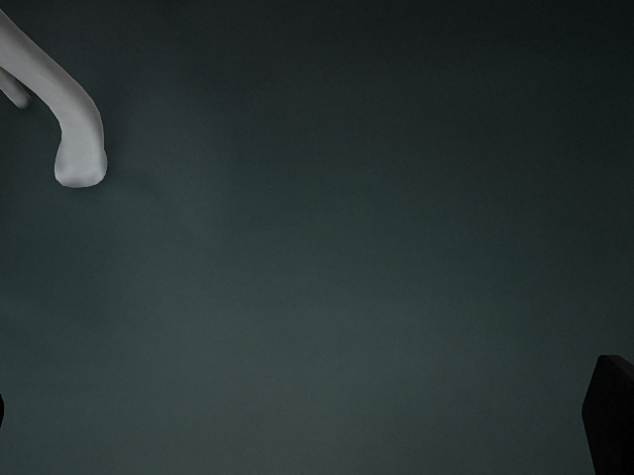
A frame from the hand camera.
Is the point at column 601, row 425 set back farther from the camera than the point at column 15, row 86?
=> no
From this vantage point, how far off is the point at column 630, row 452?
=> 0.101 metres
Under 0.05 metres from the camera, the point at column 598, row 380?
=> no
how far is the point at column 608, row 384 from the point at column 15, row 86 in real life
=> 1.070 metres
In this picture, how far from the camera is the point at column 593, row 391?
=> 0.112 metres
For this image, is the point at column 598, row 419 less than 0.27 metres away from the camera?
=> yes
